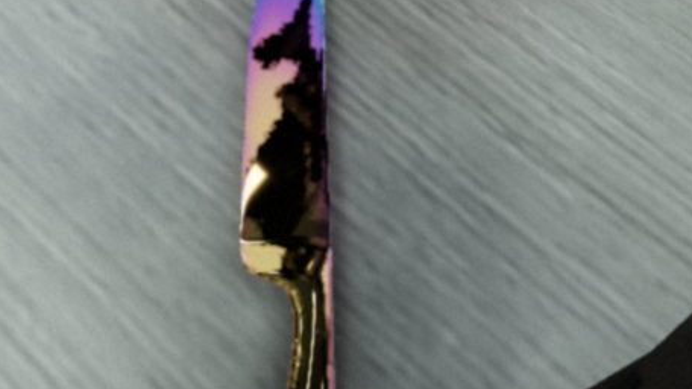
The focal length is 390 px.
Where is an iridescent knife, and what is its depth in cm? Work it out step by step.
Position in the image: (283, 47)
Opposite edges: (241, 213), (329, 209)
Size in pixels = sqrt((329 - 241)**2 + (213 - 209)**2) = 88 px
True size ~ 1.9 cm
Distance from the camera = focal length * true size / size in pixels = 390 * 1.9 / 88 = 8.4 cm
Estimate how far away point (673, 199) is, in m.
0.088
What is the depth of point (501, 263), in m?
0.085
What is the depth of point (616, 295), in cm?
8.4
